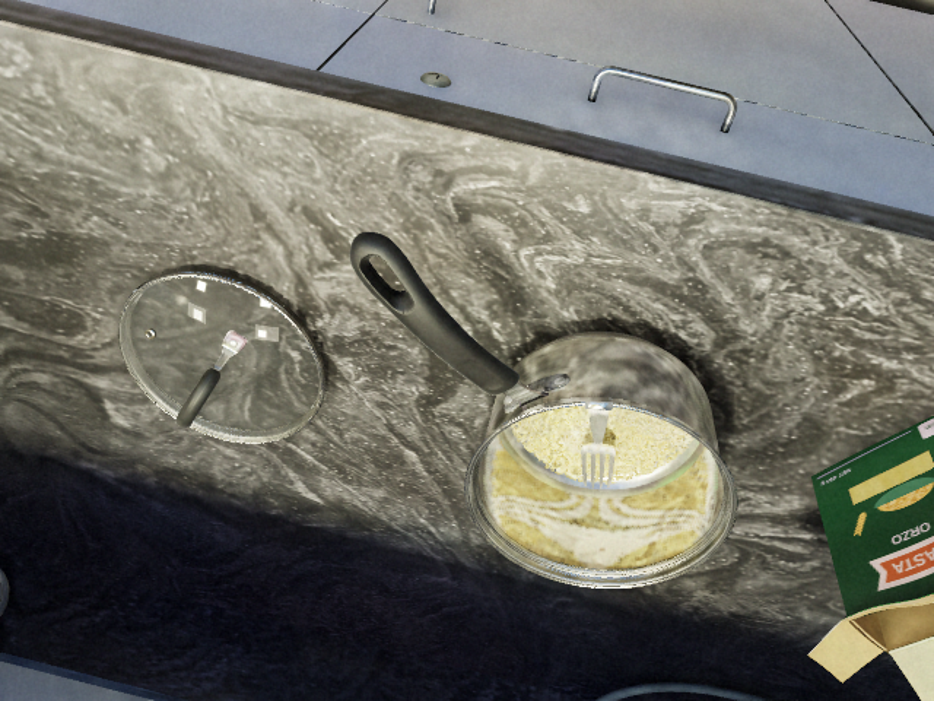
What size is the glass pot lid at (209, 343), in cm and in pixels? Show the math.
Physical span: about 16.6 cm
Edges: (146, 280), (298, 432)
Span in the image = sqrt((298 - 146)^2 + (432 - 280)^2) = 215 px
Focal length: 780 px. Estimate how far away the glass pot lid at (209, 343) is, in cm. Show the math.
Distance from the camera = focal length * physical span / span in the image = 780 * 16.6 / 215 = 60.2 cm
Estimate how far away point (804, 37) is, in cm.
84.9
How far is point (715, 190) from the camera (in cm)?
47.4
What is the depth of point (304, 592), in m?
0.803
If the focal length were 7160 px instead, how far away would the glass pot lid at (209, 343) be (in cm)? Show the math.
Distance from the camera = focal length * physical span / span in the image = 7160 * 16.6 / 215 = 552.8 cm
